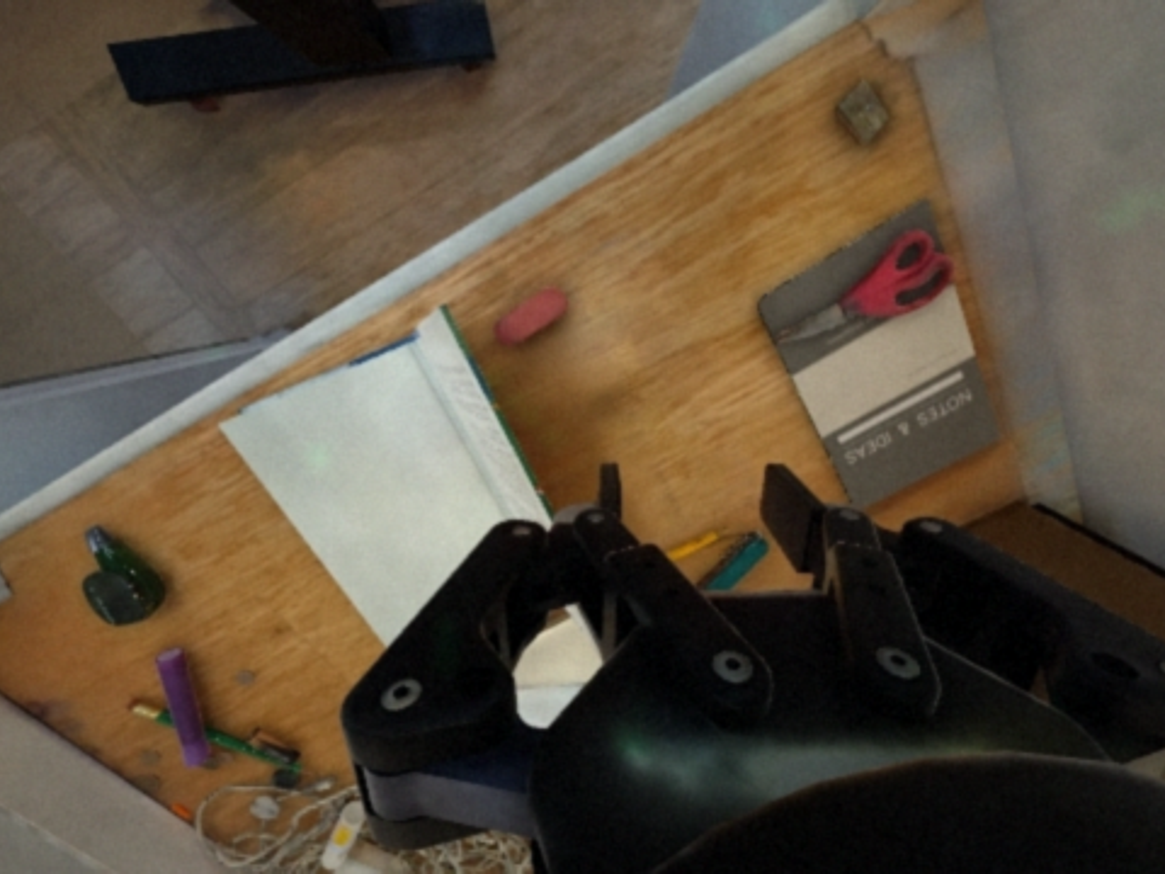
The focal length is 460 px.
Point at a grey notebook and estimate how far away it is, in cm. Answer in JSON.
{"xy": [889, 421], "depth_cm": 36.9}
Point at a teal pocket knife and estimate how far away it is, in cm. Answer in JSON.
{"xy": [731, 564], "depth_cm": 39.7}
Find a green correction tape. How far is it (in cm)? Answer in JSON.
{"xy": [122, 583], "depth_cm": 36.2}
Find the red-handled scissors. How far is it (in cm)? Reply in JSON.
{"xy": [874, 282], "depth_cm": 32.1}
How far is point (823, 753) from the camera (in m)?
0.063
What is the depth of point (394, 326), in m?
0.329
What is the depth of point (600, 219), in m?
0.314
